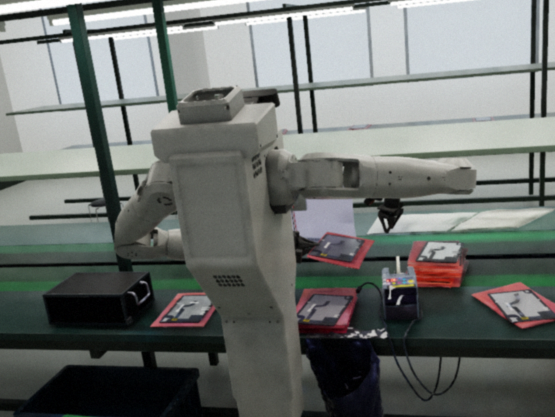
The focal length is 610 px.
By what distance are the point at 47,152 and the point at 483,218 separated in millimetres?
2173

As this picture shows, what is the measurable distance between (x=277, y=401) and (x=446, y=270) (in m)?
0.862

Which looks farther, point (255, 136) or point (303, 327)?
point (303, 327)

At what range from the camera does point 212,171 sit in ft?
4.707

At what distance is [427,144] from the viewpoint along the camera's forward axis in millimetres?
2246

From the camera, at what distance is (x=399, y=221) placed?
119.05 inches

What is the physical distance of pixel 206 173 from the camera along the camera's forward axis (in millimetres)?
1440

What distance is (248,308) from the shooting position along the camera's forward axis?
1664 millimetres

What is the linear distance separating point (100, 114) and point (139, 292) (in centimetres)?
67.4

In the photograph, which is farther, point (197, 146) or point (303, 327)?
point (303, 327)

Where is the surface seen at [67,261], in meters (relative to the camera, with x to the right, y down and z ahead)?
(-1.030, 0.258, 3.042)

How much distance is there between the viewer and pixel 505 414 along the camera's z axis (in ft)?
8.551

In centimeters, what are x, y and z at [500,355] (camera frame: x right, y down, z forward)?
(68.3, 45.2, 184.5)

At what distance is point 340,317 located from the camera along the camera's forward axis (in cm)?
199.8

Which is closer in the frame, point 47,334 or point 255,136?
point 255,136

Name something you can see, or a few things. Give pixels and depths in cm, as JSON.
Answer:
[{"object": "black case", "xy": [122, 293], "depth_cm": 218.5}, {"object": "white cloths", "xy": [519, 219], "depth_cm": 284.2}]

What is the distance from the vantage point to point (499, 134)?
2274 millimetres

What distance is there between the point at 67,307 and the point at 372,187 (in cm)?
127.2
